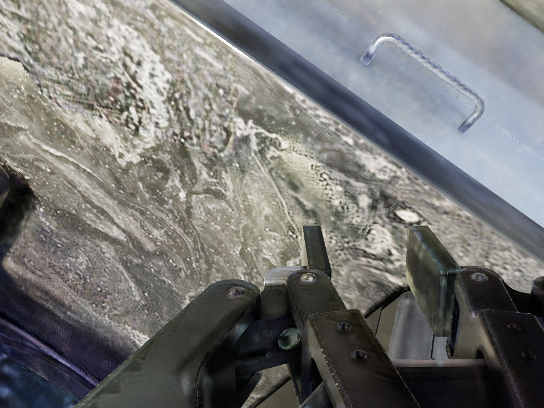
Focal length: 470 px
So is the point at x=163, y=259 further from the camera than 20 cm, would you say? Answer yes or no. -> Yes
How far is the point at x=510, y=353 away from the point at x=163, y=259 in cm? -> 37.0
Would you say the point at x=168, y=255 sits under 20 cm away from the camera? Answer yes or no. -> No
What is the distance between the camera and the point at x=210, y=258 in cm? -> 40.2
